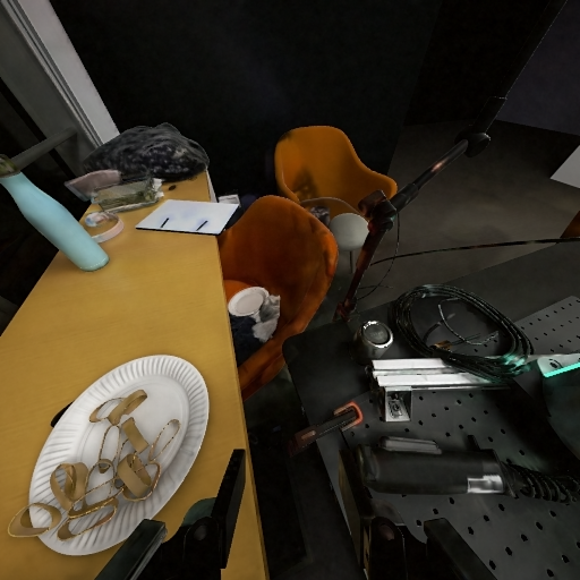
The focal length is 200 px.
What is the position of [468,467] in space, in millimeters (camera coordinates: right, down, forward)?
(209, 208, 236)

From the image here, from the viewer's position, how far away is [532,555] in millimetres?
215

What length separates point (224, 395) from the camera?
336 millimetres

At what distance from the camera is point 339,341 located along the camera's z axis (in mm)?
393

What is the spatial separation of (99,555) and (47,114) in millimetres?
1549

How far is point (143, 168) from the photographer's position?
0.861 m

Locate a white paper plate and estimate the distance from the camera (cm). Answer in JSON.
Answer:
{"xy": [189, 406], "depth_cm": 32.3}

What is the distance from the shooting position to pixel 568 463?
0.262 metres

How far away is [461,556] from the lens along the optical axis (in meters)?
0.066

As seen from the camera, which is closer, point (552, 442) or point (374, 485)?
point (374, 485)

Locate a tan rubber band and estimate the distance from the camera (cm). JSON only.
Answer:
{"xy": [66, 505], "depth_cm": 24.4}

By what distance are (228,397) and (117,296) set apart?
0.384 m

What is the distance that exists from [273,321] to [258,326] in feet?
0.174

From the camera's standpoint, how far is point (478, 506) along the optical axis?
0.781 feet

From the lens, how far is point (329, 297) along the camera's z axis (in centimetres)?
140.2

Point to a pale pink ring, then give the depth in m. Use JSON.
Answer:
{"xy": [117, 229], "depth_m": 0.648}

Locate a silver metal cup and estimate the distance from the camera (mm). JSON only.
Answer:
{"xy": [377, 338], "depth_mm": 320}

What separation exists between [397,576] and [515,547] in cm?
32.2

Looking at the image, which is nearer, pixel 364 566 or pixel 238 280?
pixel 364 566

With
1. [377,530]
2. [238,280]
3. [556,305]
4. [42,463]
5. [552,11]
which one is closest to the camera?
[377,530]

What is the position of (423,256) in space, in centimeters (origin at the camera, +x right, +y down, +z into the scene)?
(110.6, -27.8, 166.8)
